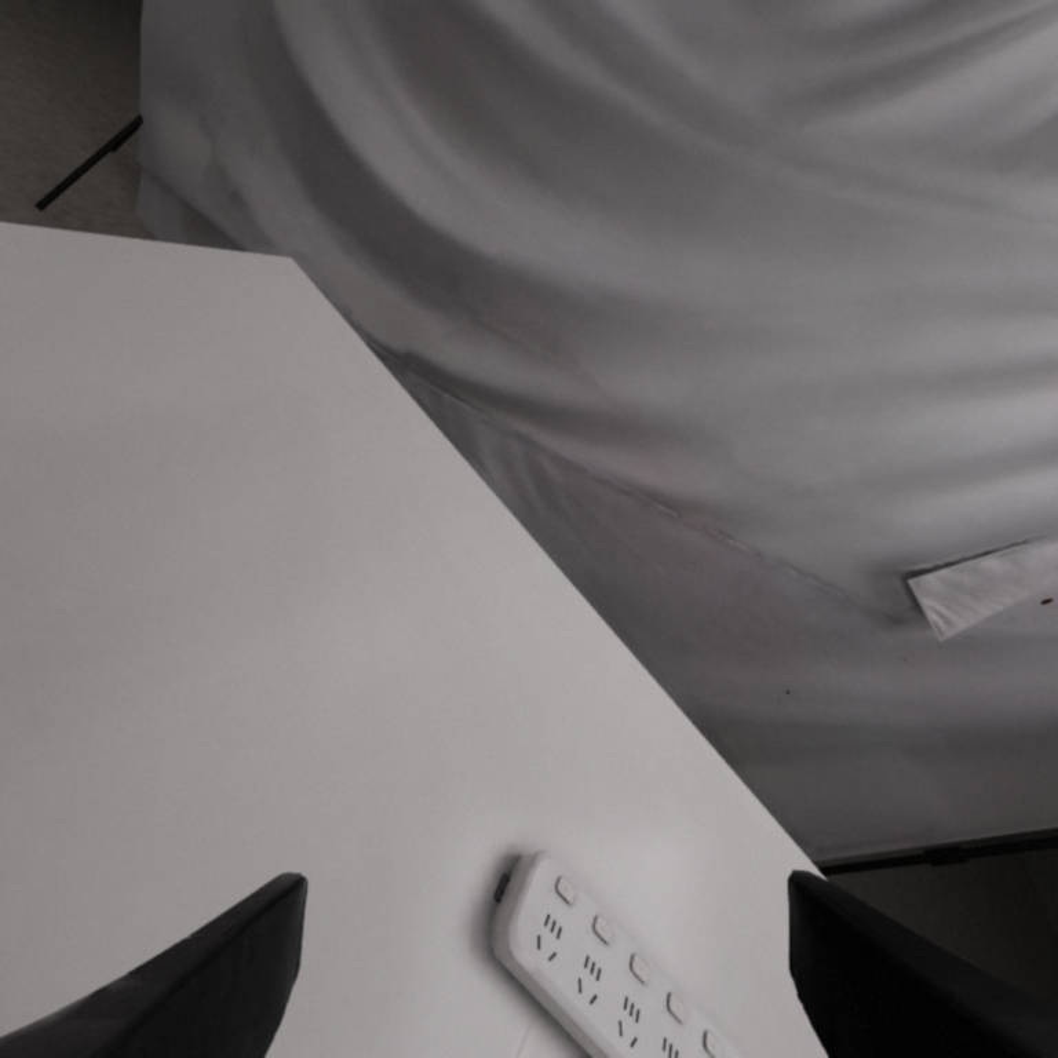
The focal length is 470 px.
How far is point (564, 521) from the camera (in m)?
1.215
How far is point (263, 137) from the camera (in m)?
1.153
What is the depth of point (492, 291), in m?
1.019
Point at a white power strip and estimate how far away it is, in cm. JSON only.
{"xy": [594, 1006], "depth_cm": 32.0}
